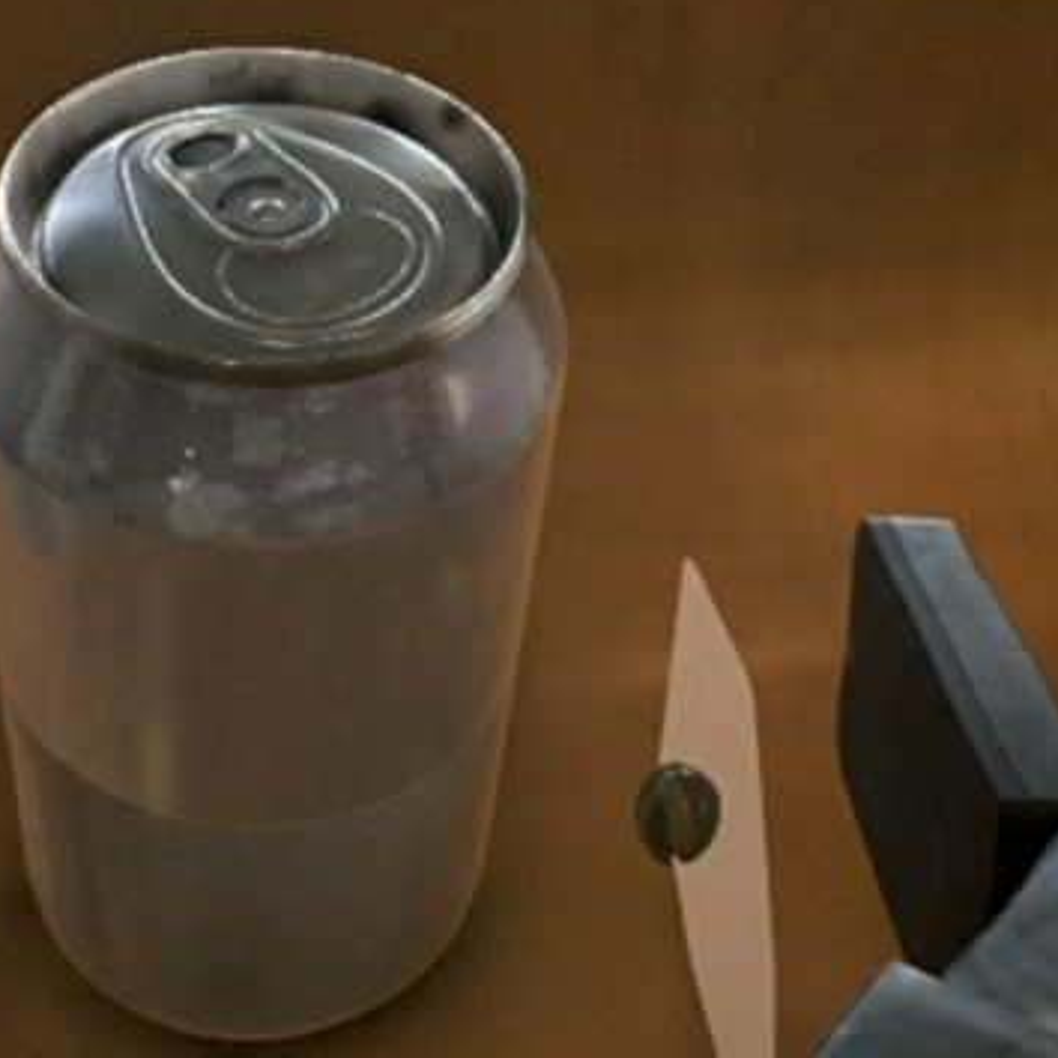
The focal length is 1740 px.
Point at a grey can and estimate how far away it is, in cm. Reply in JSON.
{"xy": [225, 467], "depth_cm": 16.2}
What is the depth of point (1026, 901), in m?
0.084
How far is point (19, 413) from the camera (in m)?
0.168
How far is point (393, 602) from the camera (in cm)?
17.5
